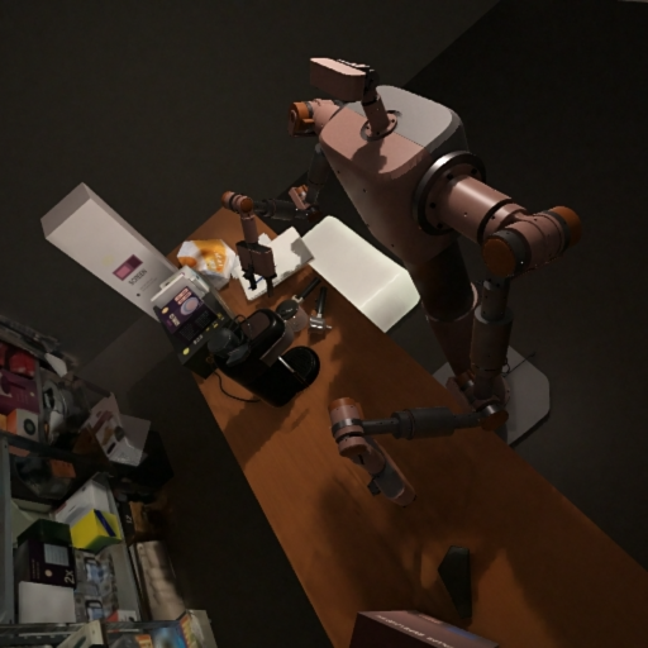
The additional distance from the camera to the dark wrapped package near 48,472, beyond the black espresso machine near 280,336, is 0.9m.
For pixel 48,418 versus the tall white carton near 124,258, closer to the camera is the tall white carton near 124,258.
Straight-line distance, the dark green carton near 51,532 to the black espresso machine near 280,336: 1.6m.
